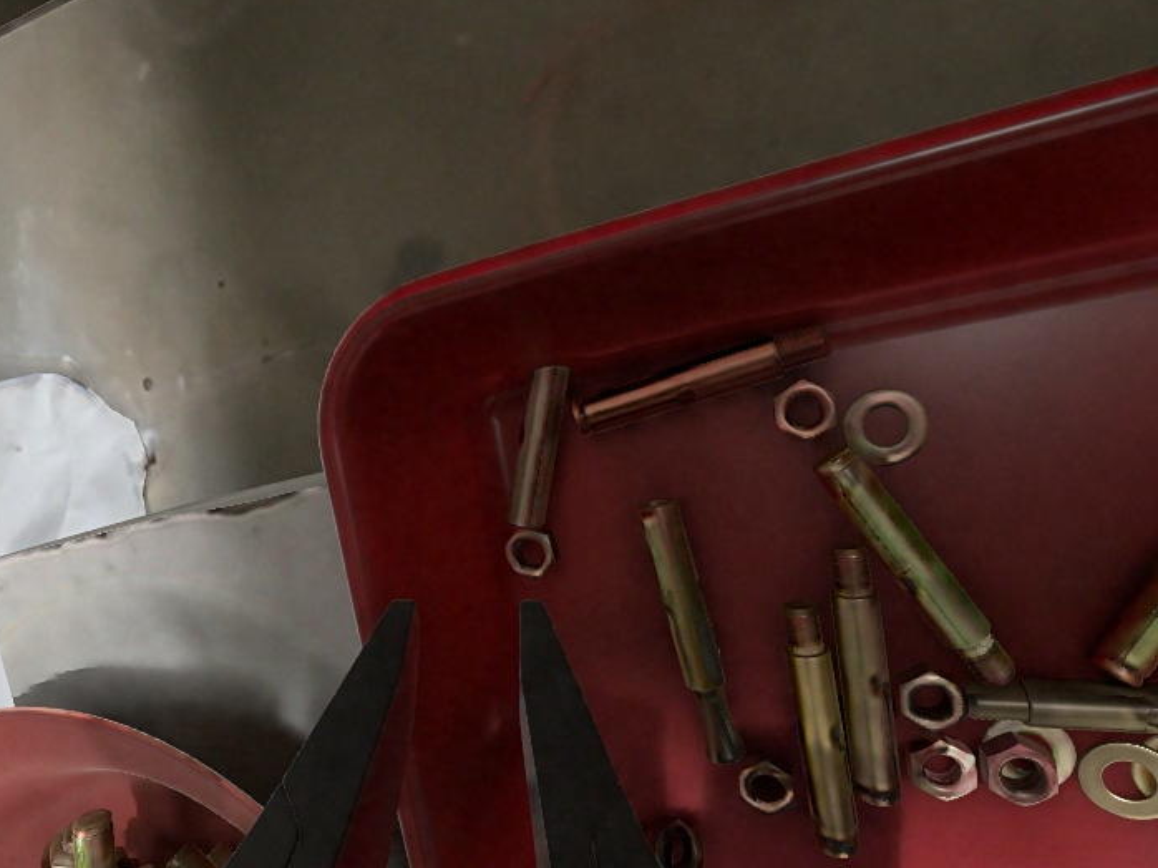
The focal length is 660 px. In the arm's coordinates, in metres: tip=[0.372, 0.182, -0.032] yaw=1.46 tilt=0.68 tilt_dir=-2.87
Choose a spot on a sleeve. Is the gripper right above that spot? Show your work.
Sleeve: pixel (523, 500)
Going straight down, the gripper lands at: (538, 543)
Offset right in the image ≈ -0.001 m
Offset up in the image ≈ 0.013 m
Image right, in the arm's axes = (cos(yaw), sin(yaw)) = (cos(1.46), sin(1.46)) = (0.111, 0.994)
Image up, in the arm's axes = (-sin(yaw), cos(yaw)) = (-0.994, 0.111)
Move = offset right * image right + offset up * image up = -0.001 * (0.111, 0.994) + 0.013 * (-0.994, 0.111) = (-0.013, 0.000) m
Target = tip + move = (0.372, 0.182) + (-0.013, 0.000) = (0.359, 0.182) m
Distance to move = sqrt((-0.013)^2 + 0.000^2) = 0.013 m
Lined up (within 0.02 m)? 0.013 < 0.02, so yes
